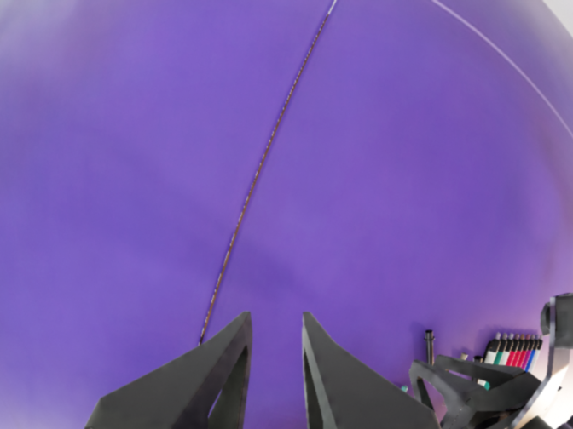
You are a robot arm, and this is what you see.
[request] Before approaching the spot at pixel 493,354, how far must I move horizontally and vertically to be lined up?
[reply] 242 mm to the right / 142 mm down.
[request] Please give the horizontal and the vertical move that line up the jaws with the spot at pixel 415,392.
[reply] 100 mm to the right / 96 mm down.
[request] Gripper-to-spot at pixel 420,392 alignment offset, please.
[reply] 101 mm to the right / 91 mm down.
[request] 200 mm forward along the gripper axis — would that still leave it short of the spot at pixel 493,354?
[reply] No.
[request] What's the approach distance from the fingertips to the spot at pixel 415,392?
[reply] 22 mm.
[request] How far should the end effector advance along its axis to be level with the spot at pixel 420,392?
[reply] 18 mm.
